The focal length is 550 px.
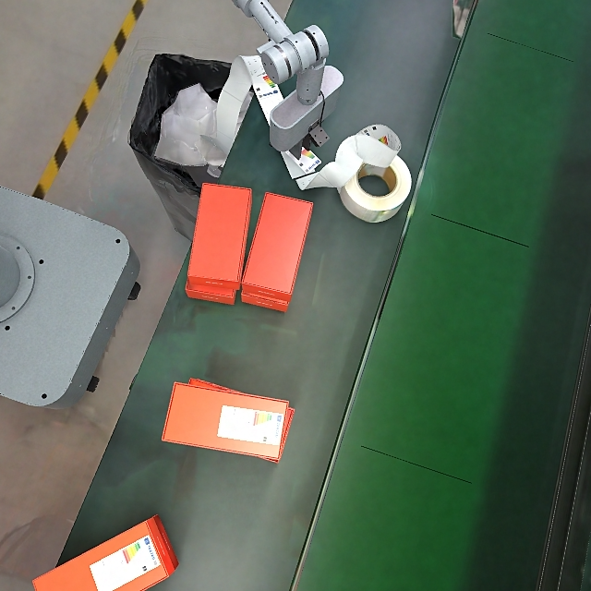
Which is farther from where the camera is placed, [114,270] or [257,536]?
[114,270]

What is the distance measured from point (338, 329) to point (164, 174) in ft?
1.93

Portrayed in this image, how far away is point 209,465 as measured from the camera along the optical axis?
98.5cm

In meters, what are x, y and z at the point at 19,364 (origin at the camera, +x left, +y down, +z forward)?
(0.683, 0.170, 1.354)

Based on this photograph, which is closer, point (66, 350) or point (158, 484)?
point (158, 484)

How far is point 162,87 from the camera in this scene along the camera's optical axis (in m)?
1.43

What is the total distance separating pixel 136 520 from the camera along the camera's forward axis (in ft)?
3.13

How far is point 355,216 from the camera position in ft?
3.71

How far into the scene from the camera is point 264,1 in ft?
2.72

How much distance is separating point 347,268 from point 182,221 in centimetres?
74.4

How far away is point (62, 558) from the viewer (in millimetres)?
929

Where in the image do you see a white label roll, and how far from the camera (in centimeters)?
(367, 149), 104.9 centimeters

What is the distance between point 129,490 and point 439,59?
111.7cm

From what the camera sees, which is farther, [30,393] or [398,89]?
[30,393]

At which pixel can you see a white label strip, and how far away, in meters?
[249, 69], 1.156 meters

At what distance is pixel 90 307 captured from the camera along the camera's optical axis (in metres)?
1.40

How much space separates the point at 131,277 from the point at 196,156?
0.40m

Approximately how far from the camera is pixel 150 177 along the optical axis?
56.12 inches

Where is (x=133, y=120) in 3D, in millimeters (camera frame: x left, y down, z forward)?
(387, -418, 1306)

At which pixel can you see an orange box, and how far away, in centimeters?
[56,579], 82.4 centimeters
